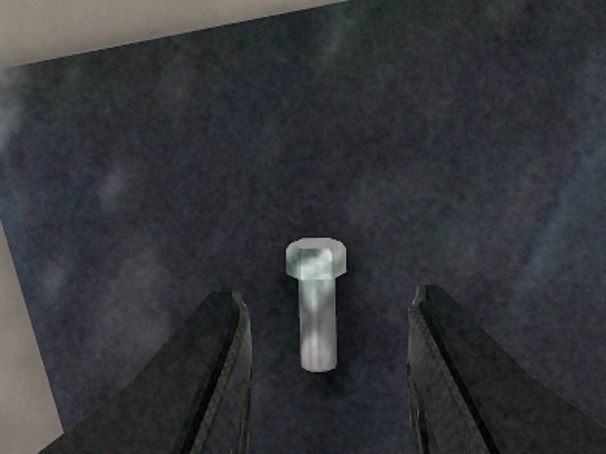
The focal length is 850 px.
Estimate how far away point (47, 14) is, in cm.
14.3
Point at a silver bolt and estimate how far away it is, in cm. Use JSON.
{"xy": [313, 252], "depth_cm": 13.5}
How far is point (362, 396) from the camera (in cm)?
14.9
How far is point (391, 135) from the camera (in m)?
0.14
